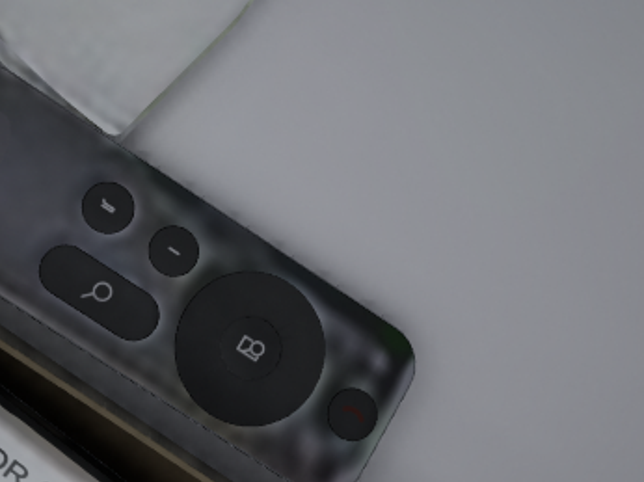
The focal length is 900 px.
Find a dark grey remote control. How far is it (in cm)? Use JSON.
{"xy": [123, 255], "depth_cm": 22.2}
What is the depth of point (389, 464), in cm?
23.5
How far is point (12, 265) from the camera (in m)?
0.217
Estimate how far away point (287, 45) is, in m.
0.246
